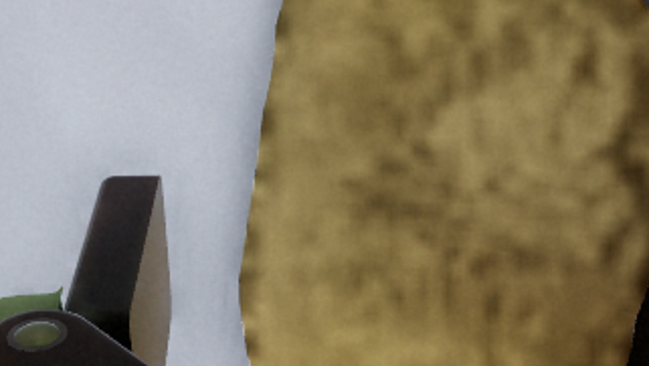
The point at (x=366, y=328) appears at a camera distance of 18.7 cm.
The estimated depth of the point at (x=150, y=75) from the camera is 18.0 cm.
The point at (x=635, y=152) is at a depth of 18.1 cm.
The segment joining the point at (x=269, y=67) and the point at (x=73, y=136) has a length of 3.2 cm.
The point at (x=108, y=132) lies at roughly 18.3 cm from the camera.
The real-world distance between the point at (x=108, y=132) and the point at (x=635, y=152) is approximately 7.9 cm.
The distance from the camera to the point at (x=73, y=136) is 18.2 cm.
